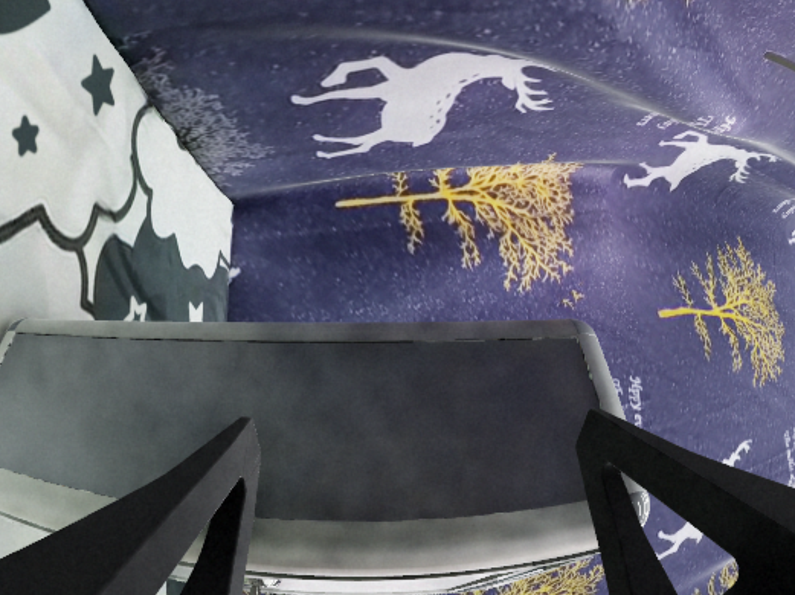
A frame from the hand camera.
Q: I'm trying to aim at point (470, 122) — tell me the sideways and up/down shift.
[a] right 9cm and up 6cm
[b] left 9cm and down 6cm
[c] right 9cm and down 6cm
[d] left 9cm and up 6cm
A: [a]
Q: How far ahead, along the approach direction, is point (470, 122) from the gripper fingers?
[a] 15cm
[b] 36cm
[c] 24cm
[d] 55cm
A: [b]
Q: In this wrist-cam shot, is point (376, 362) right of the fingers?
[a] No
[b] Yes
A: [a]
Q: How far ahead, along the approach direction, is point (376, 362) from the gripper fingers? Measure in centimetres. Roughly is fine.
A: 5cm.
